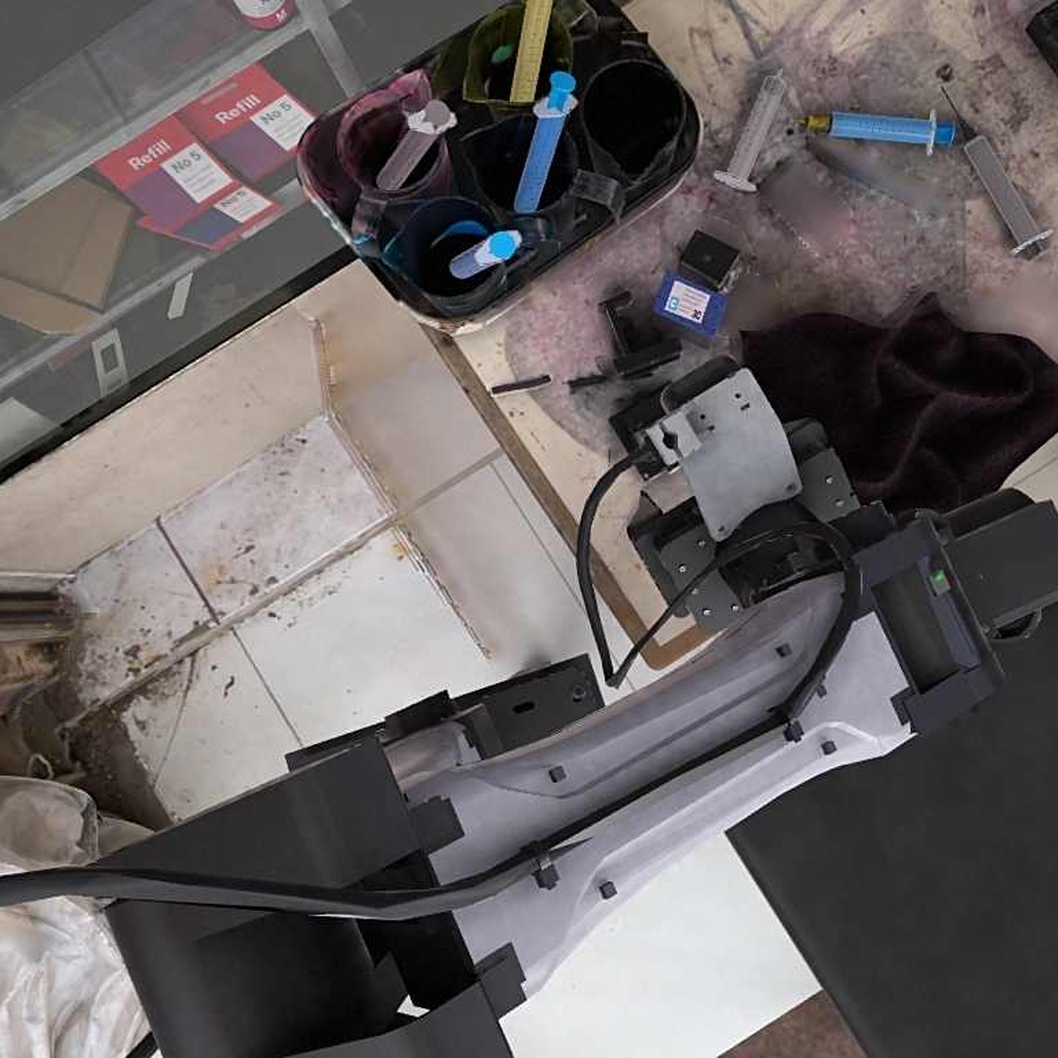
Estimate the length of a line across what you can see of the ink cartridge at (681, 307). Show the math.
True span ≈ 4.3 cm
Edges: (657, 296), (718, 324)
Apparent span = sqrt((718 - 657)^2 + (324 - 296)^2) = 67 px
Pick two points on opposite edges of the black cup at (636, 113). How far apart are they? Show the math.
True span ≈ 6.4 cm
Edges: (582, 129), (684, 99)
Apparent span = sqrt((684 - 582)^2 + (129 - 99)^2) = 106 px
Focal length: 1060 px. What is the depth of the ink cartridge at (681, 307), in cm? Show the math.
Distance = focal length * true span / apparent span = 1060 * 4.3 / 67 = 68.0 cm
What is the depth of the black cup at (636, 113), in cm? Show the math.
Distance = focal length * true span / apparent span = 1060 * 6.4 / 106 = 64.0 cm
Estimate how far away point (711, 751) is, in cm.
30.7
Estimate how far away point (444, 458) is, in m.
1.33
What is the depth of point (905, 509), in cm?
68.7
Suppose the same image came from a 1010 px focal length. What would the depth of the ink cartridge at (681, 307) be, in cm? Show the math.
Distance = focal length * true span / apparent span = 1010 * 4.3 / 67 = 64.8 cm
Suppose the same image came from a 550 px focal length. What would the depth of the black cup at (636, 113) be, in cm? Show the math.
Distance = focal length * true span / apparent span = 550 * 6.4 / 106 = 33.2 cm
